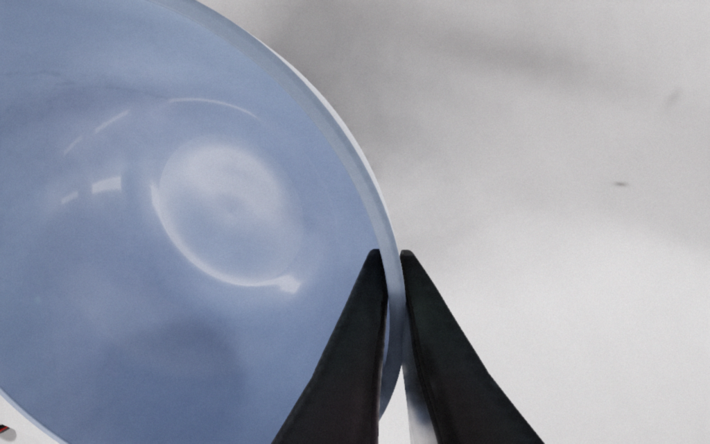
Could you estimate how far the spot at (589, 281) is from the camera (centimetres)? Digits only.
17.4
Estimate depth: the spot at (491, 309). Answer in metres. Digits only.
0.188
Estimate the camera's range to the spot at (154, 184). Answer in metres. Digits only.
0.160
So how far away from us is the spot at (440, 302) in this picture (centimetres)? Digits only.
9.3
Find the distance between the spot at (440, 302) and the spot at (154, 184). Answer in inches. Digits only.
4.4
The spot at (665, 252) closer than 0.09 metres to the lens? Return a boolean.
False
